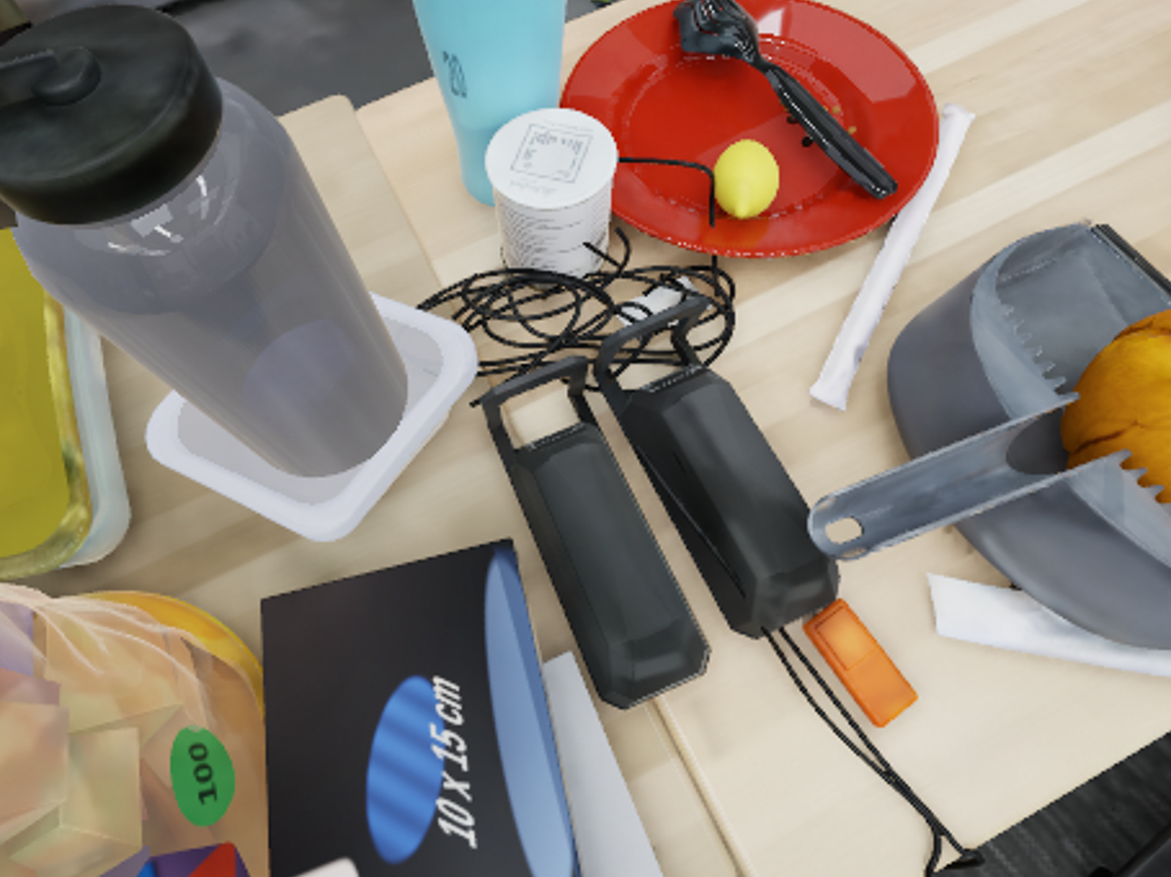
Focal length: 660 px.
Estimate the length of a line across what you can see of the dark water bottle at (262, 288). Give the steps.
Physical span ~ 8.1 cm
Opposite edges: (144, 367), (339, 237)
Span in pixels = sqrt((339 - 144)**2 + (367 - 237)**2) = 234 px
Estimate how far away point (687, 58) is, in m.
0.527
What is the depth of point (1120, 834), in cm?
103.7
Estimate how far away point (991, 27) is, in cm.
51.6
